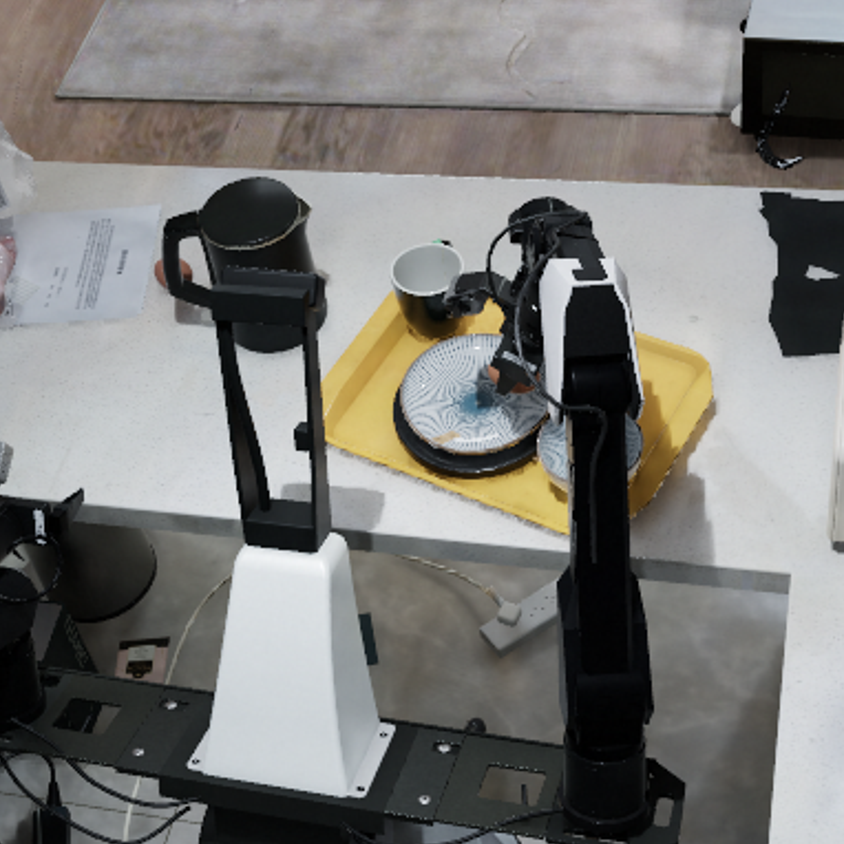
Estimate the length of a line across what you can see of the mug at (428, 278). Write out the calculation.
Actual size ≈ 11.7 cm
Endpoints: (423, 245), (439, 339)
Size in pixels = √((439 - 423)² + (339 - 245)²) = 95 px
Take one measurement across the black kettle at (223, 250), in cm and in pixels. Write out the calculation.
Actual size ≈ 20.5 cm
Endpoints: (165, 278), (311, 210)
Size in pixels = √((311 - 165)² + (278 - 210)²) = 161 px
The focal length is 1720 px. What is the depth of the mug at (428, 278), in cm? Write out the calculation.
Depth = focal length · actual size / size in pixels = 1720 · 11.7 / 95 = 211.8 cm
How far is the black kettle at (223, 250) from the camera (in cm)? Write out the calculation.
Depth = focal length · actual size / size in pixels = 1720 · 20.5 / 161 = 219.0 cm
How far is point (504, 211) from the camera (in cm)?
226.4
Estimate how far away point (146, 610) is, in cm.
296.6
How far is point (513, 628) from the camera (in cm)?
277.6
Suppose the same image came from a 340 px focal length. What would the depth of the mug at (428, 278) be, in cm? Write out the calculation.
Depth = focal length · actual size / size in pixels = 340 · 11.7 / 95 = 41.9 cm
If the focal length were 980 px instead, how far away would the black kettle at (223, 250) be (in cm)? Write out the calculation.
Depth = focal length · actual size / size in pixels = 980 · 20.5 / 161 = 124.8 cm
